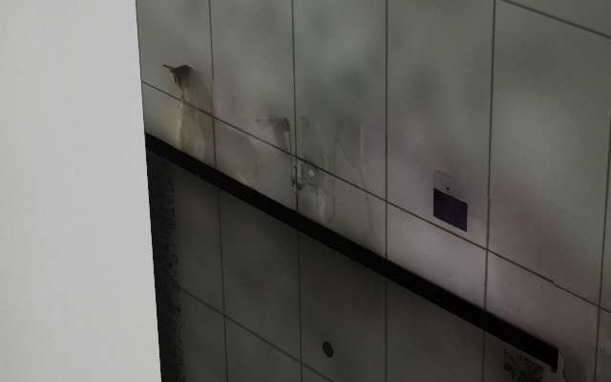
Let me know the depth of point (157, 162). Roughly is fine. 480 centimeters.
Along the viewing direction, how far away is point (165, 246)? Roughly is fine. 491 centimeters.
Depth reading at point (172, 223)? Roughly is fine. 484 centimeters.
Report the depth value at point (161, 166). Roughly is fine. 479 centimeters.
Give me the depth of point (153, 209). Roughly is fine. 490 centimeters.
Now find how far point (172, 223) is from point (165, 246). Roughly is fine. 10 centimeters.
